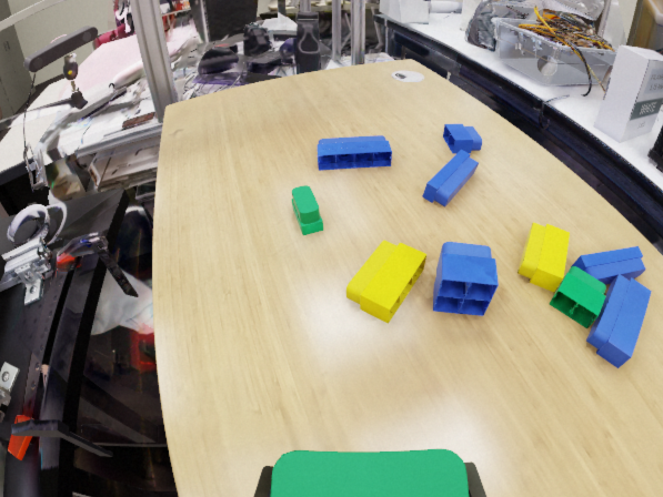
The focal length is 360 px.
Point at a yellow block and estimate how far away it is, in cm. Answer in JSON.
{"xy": [377, 296], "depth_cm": 39.3}
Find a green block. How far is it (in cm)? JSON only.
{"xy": [583, 294], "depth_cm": 38.5}
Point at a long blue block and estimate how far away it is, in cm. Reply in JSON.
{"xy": [458, 165], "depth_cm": 57.2}
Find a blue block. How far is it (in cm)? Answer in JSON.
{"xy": [628, 266], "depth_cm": 41.7}
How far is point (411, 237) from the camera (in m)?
0.50
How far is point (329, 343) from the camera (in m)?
0.39
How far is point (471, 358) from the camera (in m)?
0.37
